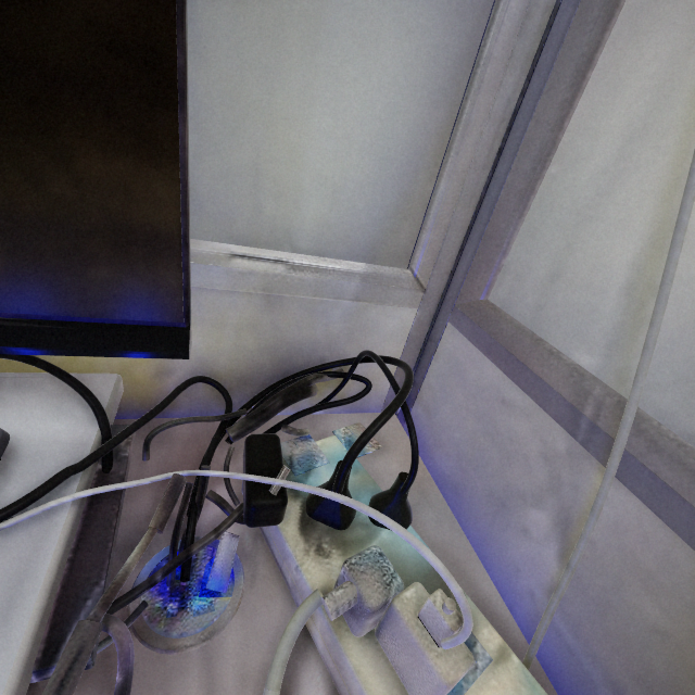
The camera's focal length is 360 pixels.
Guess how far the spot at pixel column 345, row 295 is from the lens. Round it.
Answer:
About 31 centimetres.
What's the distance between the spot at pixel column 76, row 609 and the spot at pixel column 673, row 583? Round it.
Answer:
About 28 centimetres.
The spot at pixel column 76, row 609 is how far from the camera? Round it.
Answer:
About 16 centimetres.
